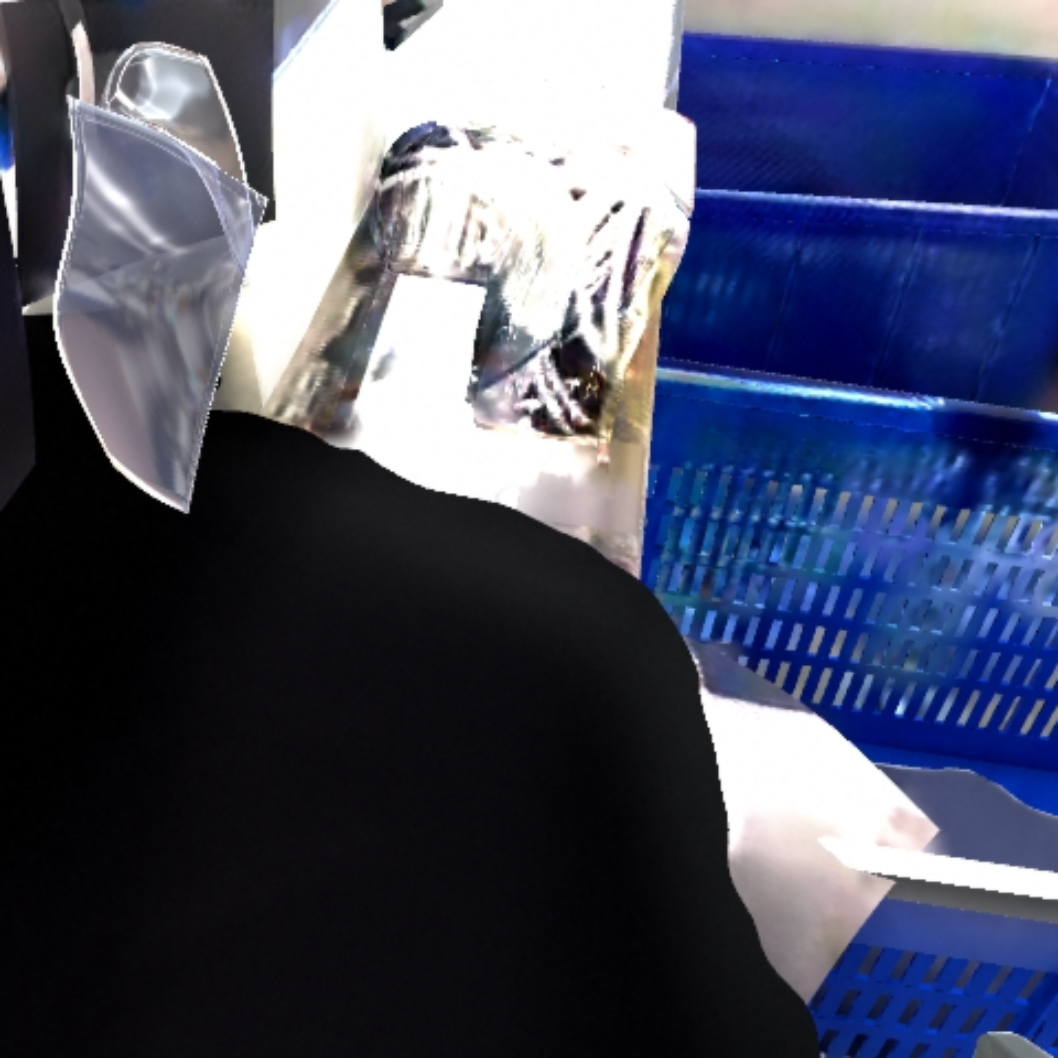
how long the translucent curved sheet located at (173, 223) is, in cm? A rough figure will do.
11 cm.

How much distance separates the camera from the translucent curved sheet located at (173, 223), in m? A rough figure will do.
0.30 m.

